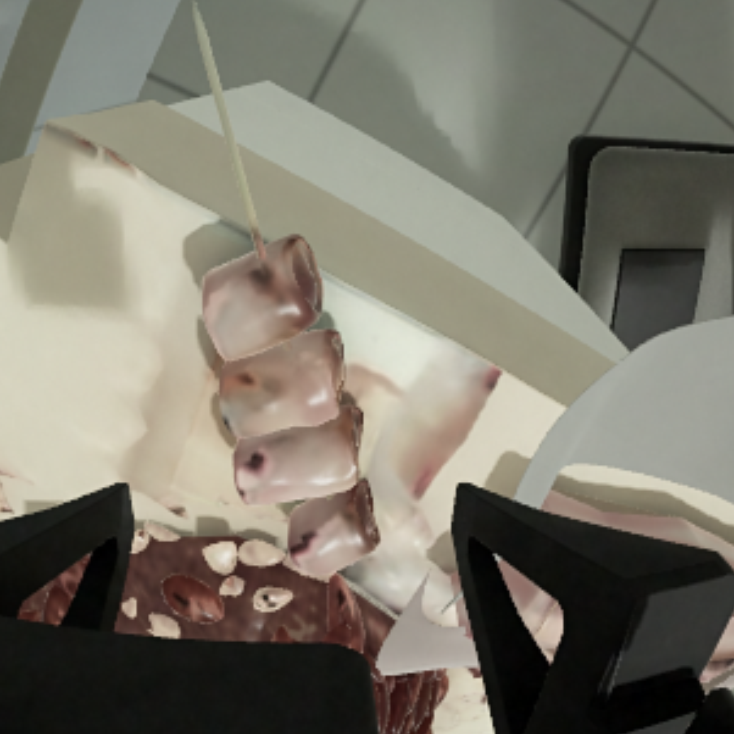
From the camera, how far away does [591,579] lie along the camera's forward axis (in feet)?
0.262

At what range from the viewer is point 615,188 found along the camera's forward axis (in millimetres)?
786

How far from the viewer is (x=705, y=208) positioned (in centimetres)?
79.7

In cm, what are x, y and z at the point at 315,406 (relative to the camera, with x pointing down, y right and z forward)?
(1.4, -1.9, 22.4)

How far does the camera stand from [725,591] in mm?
72

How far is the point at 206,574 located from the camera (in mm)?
290

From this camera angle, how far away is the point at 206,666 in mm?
59

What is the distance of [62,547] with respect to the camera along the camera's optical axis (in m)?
0.095

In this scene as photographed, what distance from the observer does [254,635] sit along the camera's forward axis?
0.940 ft

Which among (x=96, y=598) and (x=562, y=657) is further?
(x=96, y=598)

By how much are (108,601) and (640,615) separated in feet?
0.338

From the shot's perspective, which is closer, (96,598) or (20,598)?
(20,598)

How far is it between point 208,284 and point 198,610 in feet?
0.541

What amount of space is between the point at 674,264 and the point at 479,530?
847mm

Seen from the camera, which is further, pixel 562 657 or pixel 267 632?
pixel 267 632

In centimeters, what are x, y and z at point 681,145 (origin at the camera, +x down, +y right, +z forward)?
(-33.2, 51.2, 84.5)

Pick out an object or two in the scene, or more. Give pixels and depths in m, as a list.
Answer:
- meat skewer (267, 386): 0.220 m

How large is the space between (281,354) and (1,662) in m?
0.173
